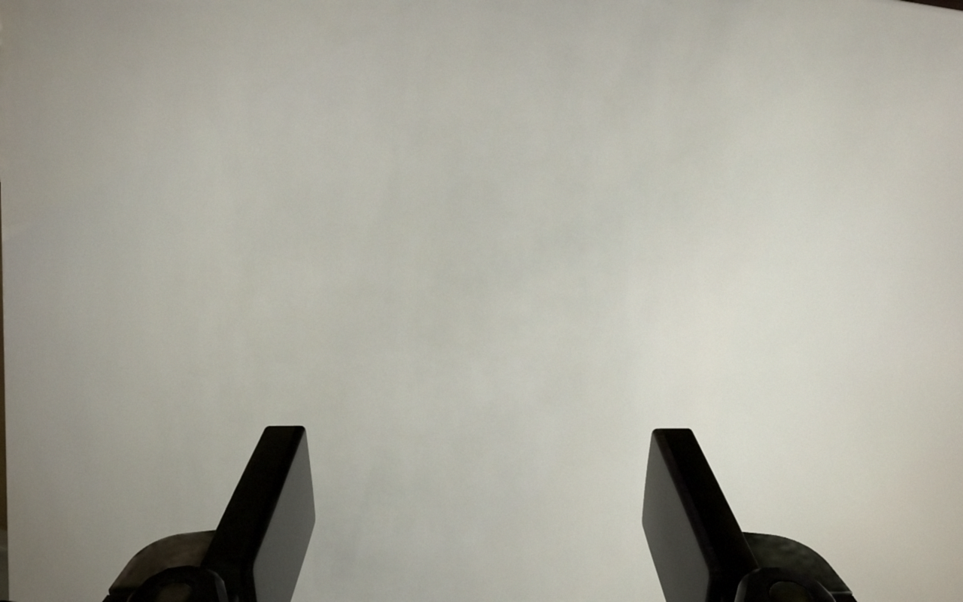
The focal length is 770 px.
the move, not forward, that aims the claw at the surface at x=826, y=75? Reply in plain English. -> 22.0 cm to the right and 2.3 cm up in the tool frame.
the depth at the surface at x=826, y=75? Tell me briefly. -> It's roughly 49.3 cm from the lens.
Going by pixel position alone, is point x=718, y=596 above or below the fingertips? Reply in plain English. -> Point x=718, y=596 appears below the fingertips in the photo.
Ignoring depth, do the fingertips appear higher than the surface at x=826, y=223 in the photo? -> No.
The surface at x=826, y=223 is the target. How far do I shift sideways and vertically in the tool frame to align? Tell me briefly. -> Move 23.1 cm to the right and 7.1 cm down.
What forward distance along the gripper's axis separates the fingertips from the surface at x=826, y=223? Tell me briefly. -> 37.4 cm.
